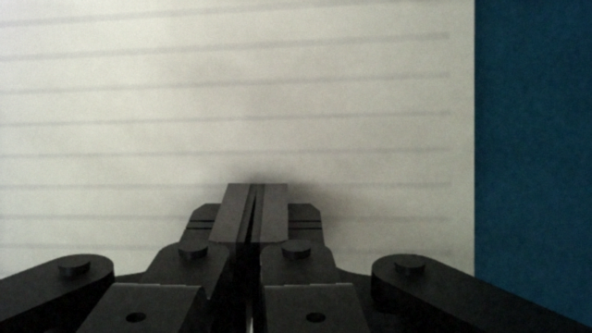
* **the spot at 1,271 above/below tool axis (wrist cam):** down: 0.021 m
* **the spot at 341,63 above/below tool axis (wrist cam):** up: 0.038 m
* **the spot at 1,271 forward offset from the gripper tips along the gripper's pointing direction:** 0.024 m
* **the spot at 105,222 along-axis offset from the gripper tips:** 0.017 m
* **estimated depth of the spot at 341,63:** 0.145 m
